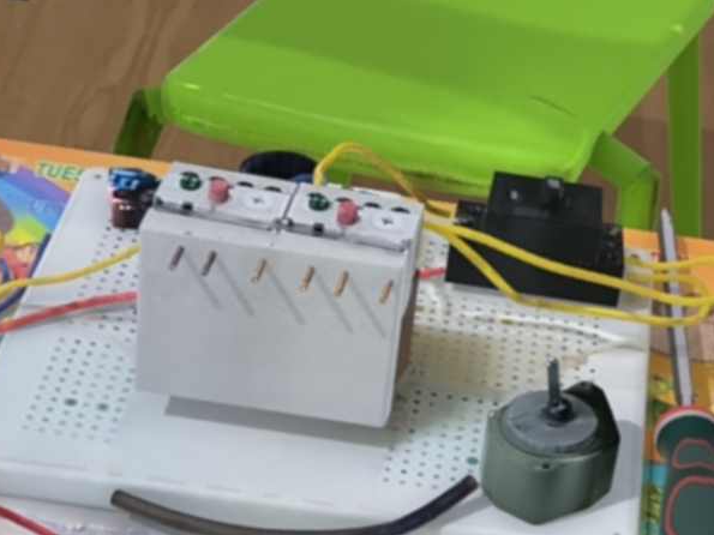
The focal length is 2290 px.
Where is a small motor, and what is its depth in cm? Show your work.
Location: (571, 457)
Endpoints: (493, 504), (607, 399)
Span in the image = sqrt((607 - 493)**2 + (504 - 399)**2) = 155 px
Physical span ~ 5.8 cm
Distance from the camera = focal length * physical span / span in the image = 2290 * 5.8 / 155 = 85.7 cm
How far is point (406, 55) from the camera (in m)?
1.236
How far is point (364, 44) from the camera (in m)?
1.240
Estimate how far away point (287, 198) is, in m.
0.794
